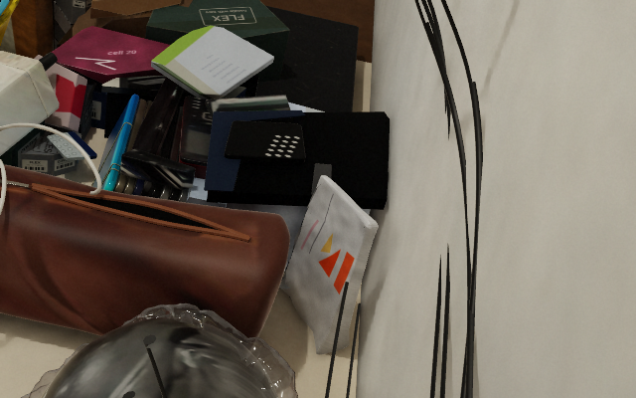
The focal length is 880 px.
From the lens, the white green packaging at (219, 69) is about 968 millimetres away.
The real-world distance between the black glossy casing at (172, 174) and the thin black slab at (254, 144) is approximately 87 millimetres.
The depth of the black glossy casing at (172, 174) is 853 millimetres.
The image puts the bright blue slab at (120, 131) at a depth of 933 millimetres.
The estimated distance from the spot at (444, 0) to the spot at (306, 26) is 703 millimetres.
